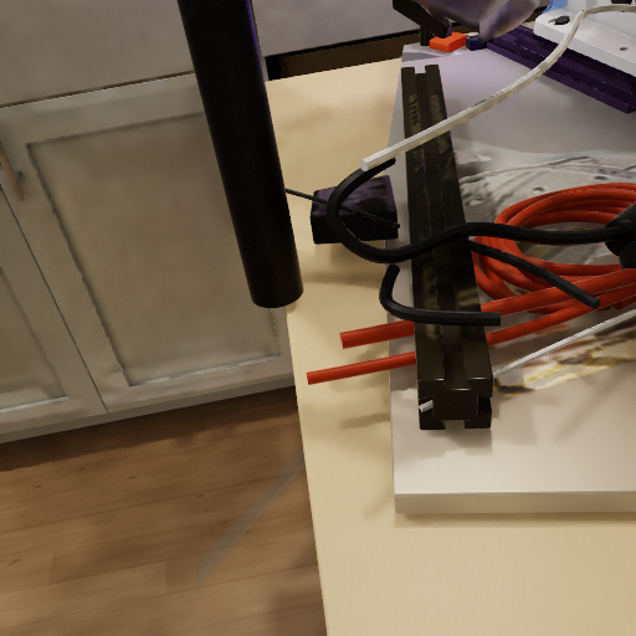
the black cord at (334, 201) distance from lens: 30.8 cm
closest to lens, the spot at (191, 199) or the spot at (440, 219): the spot at (440, 219)
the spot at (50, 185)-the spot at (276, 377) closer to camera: the spot at (50, 185)
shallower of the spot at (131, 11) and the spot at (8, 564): the spot at (131, 11)
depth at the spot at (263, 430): 135.0 cm
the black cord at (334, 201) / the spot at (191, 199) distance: 78.3 cm
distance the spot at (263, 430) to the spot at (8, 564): 51.2 cm
